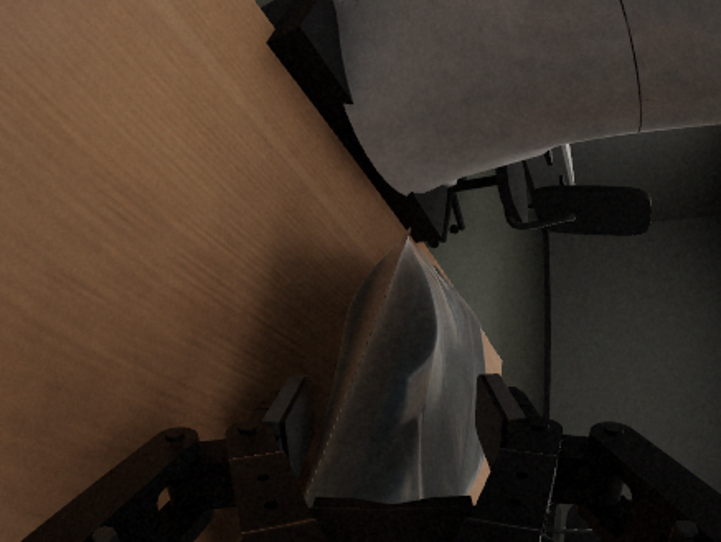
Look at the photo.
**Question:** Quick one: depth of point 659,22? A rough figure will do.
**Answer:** 15 cm

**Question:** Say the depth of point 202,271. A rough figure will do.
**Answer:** 15 cm

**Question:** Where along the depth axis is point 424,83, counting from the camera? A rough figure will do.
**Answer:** 20 cm

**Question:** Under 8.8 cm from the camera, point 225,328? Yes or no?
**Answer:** no

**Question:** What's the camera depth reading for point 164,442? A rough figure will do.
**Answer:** 10 cm

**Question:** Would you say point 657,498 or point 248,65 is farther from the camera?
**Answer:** point 248,65

